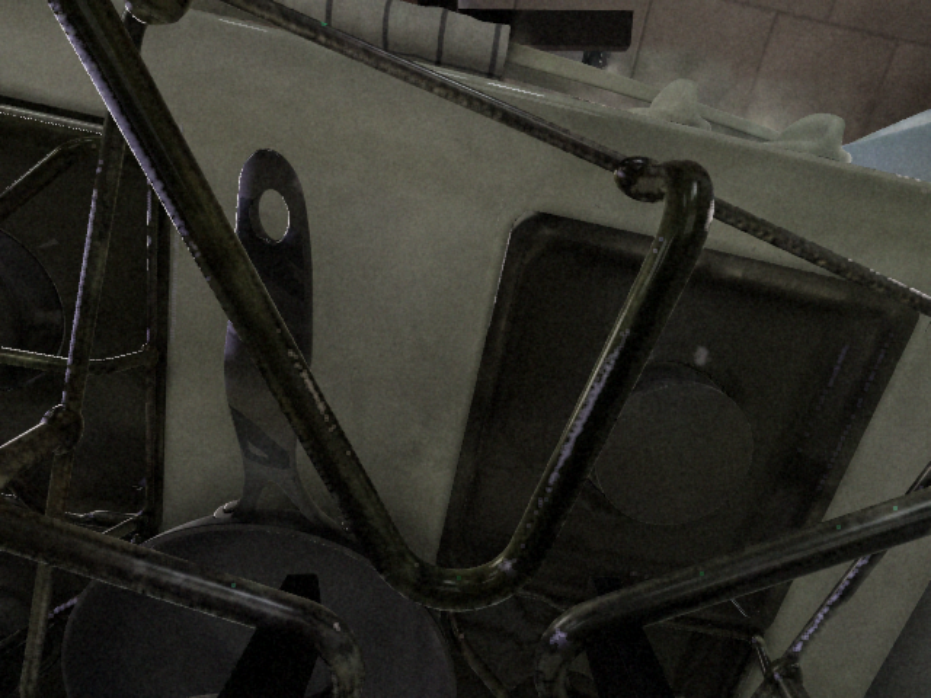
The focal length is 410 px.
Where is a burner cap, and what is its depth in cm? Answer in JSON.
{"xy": [691, 434], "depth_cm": 22.4}
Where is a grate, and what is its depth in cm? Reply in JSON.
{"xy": [197, 217], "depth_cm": 6.1}
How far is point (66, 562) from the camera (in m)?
0.076
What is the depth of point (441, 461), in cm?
23.9
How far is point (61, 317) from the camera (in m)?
0.231
